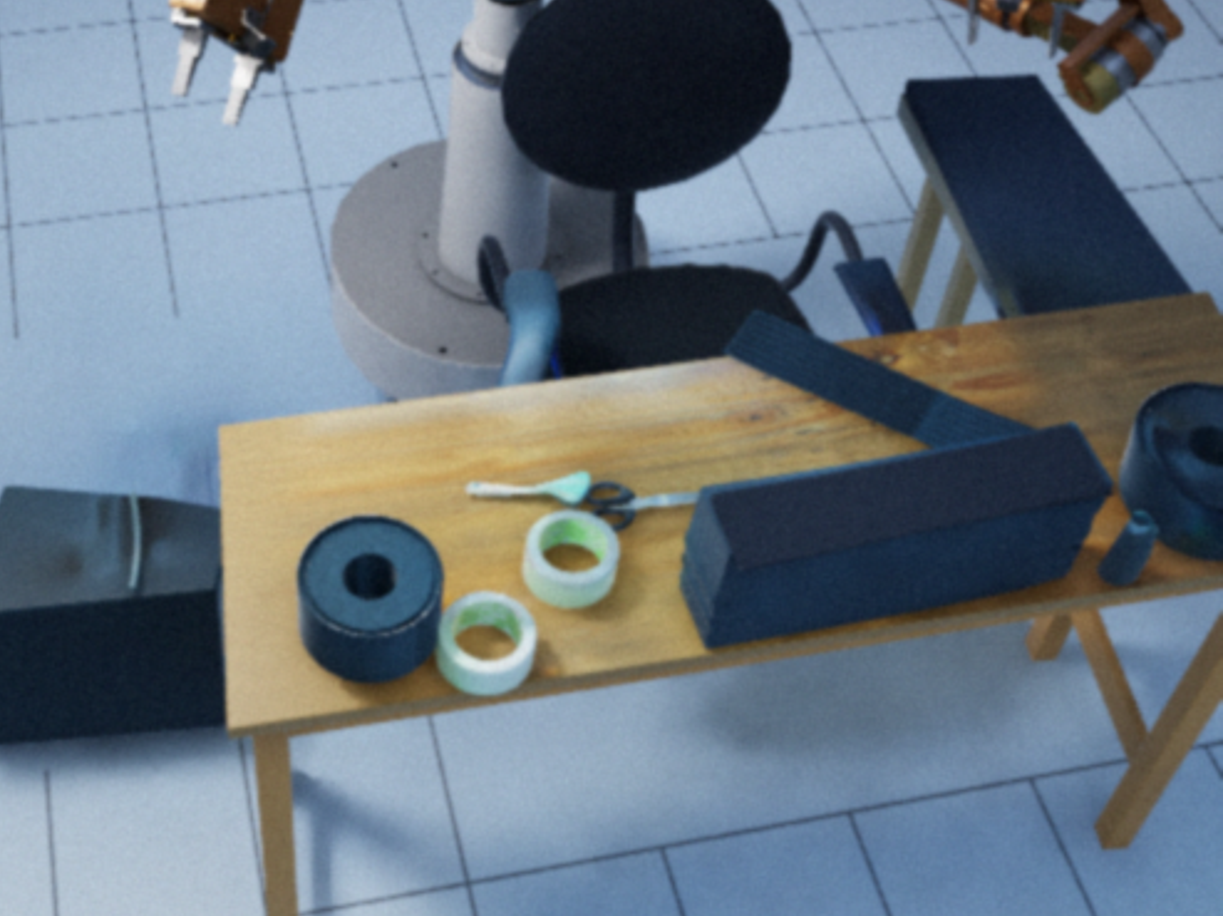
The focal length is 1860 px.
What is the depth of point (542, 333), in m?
2.507
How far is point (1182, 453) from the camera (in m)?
2.173
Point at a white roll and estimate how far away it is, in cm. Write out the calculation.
Pixel: (517, 666)
Opposite edges: (479, 694), (492, 593)
Size in pixels = √((492 − 479)² + (694 − 593)²) = 102 px
True size ≈ 11.2 cm
Depth = focal length × true size ÷ size in pixels = 1860 × 11.2 ÷ 102 = 204.2 cm
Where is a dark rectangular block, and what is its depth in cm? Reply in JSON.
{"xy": [981, 482], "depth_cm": 201.1}
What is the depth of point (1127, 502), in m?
2.222
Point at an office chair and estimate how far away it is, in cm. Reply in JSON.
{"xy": [618, 60], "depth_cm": 261.2}
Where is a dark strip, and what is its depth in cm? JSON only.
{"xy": [842, 388], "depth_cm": 233.8}
